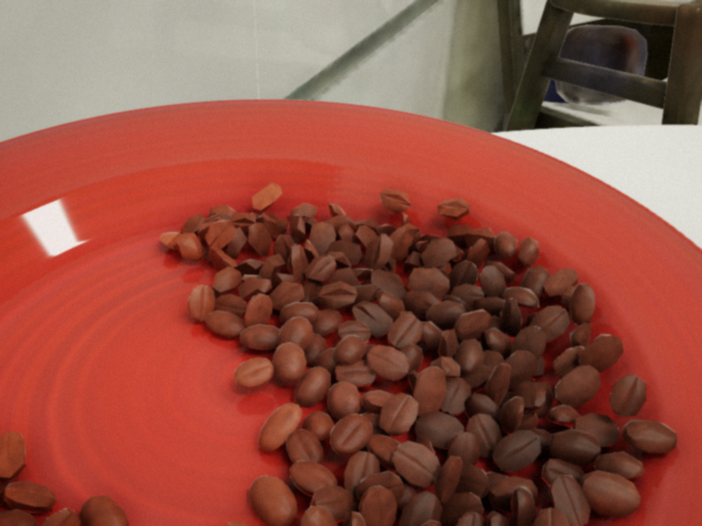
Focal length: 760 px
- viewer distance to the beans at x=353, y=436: 171 millimetres
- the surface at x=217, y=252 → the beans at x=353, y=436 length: 87 millimetres
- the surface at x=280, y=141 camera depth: 278 millimetres
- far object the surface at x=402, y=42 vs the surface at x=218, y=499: the surface at x=402, y=42
